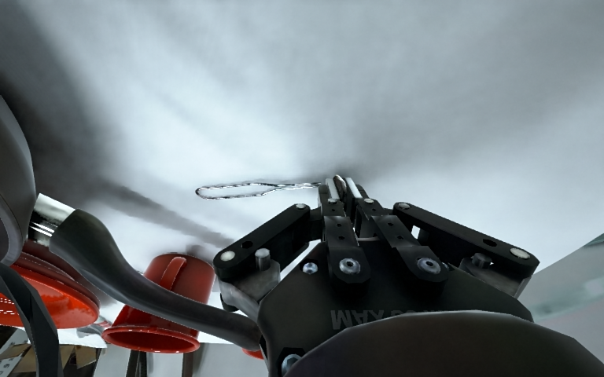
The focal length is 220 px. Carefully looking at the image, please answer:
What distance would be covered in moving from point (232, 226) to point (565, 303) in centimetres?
71.1

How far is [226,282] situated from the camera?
0.082 m

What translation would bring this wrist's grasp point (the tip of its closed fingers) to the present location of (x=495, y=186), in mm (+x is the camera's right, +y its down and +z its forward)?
(134, -3, 10)

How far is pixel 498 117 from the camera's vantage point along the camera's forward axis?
0.141 metres

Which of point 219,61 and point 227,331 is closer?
point 219,61

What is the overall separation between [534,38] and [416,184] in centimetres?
10.5

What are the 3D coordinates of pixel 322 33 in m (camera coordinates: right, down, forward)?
(0.011, -0.080, 0.112)

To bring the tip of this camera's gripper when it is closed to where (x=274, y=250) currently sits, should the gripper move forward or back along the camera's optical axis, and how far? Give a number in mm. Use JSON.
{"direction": "back", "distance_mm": 70}

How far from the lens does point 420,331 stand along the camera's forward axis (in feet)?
0.115

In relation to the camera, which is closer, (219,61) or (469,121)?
(219,61)

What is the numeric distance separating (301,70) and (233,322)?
0.199 metres

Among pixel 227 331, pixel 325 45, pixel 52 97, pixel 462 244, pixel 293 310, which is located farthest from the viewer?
pixel 227 331

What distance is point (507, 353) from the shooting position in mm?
32

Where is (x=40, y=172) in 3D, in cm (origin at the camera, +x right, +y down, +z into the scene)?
(-21.3, -1.3, 17.6)

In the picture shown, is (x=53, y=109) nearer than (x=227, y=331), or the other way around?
(x=53, y=109)

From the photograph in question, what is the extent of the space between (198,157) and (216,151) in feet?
0.052

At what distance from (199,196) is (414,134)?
0.592ft

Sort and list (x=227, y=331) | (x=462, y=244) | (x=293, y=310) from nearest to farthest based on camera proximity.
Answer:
1. (x=293, y=310)
2. (x=462, y=244)
3. (x=227, y=331)

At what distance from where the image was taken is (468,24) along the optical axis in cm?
10.9

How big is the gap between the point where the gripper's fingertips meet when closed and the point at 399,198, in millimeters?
63

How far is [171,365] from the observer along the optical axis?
1.012m

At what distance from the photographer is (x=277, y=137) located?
15.3cm

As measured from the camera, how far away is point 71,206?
0.667 feet

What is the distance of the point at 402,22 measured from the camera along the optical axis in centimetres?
10.8

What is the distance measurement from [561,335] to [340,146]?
0.437 feet

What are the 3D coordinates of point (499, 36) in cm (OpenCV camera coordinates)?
(10.2, -7.9, 11.2)

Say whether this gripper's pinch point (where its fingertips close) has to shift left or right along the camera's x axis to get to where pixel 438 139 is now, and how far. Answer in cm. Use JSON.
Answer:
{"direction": "right", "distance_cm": 6.8}
